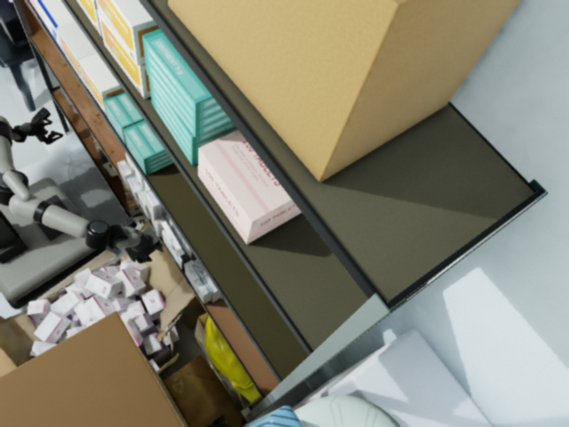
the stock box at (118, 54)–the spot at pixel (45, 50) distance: 1222 millimetres
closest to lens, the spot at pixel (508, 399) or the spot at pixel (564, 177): the spot at pixel (564, 177)
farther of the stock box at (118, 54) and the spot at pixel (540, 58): the stock box at (118, 54)
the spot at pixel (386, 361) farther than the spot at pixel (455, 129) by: 408 millimetres
